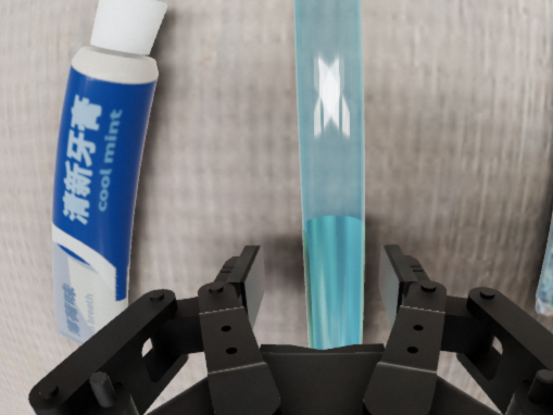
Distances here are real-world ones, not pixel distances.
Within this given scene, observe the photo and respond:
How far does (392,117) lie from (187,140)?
0.296 feet

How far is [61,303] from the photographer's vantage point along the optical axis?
0.177 metres

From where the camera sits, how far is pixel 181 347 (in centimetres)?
10.9

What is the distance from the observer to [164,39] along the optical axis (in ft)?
0.488

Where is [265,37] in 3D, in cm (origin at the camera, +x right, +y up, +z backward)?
(-0.6, 7.2, -14.4)

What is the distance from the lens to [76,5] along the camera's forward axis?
5.80 inches

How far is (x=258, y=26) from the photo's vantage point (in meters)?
0.143

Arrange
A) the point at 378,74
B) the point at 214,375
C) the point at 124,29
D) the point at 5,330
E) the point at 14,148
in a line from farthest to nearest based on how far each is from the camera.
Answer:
1. the point at 5,330
2. the point at 14,148
3. the point at 378,74
4. the point at 124,29
5. the point at 214,375

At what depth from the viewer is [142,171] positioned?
0.167 m

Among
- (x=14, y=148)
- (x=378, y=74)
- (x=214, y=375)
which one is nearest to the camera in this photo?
(x=214, y=375)

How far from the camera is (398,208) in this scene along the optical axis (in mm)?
158

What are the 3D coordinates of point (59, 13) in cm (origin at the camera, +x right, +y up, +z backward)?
(-11.4, 10.0, -14.9)

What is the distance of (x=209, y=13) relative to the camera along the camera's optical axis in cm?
14.3

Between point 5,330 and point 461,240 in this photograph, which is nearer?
point 461,240

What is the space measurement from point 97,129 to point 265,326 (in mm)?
125

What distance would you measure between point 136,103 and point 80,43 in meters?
0.062

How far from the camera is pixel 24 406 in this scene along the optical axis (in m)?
0.247

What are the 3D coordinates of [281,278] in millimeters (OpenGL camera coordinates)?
(2, -34, -175)

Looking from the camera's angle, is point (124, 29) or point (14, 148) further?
point (14, 148)

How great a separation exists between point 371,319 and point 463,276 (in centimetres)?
5.2

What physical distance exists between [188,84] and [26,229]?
0.134 meters

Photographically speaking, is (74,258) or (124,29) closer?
(124,29)

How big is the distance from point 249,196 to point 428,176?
0.081 metres
